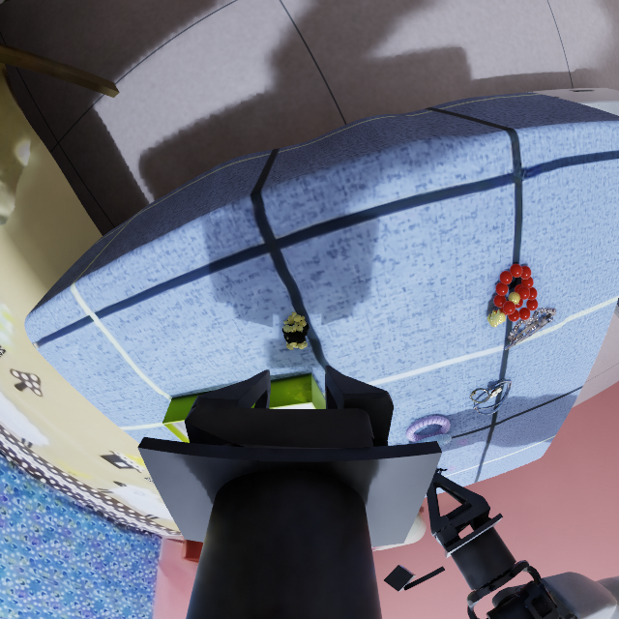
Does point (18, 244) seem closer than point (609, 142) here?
No

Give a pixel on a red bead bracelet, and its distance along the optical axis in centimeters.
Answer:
(519,292), 19.9 centimeters

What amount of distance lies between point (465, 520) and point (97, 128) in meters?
0.940

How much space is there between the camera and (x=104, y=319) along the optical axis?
22.6 cm

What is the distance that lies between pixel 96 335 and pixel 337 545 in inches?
10.50

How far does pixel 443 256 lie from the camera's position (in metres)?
0.196

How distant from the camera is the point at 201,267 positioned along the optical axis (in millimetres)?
198

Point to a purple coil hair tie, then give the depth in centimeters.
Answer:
[412,427], 32.1 centimeters

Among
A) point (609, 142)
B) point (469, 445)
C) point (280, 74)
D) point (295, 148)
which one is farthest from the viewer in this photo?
point (280, 74)

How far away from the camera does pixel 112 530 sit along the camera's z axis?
0.972m

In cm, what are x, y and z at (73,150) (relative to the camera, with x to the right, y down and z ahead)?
(-56.7, -38.3, 52.8)

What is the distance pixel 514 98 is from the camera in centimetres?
21.4

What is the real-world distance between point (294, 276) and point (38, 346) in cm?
29.7

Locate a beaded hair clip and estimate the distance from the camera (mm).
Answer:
(543, 321), 224 mm

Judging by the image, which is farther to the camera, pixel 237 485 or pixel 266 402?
pixel 266 402

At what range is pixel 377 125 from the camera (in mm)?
220

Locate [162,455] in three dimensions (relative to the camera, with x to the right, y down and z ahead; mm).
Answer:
(-49, 49, 88)

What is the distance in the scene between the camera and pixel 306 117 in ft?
1.757

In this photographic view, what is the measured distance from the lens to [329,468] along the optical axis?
89 millimetres

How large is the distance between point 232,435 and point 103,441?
65.1cm
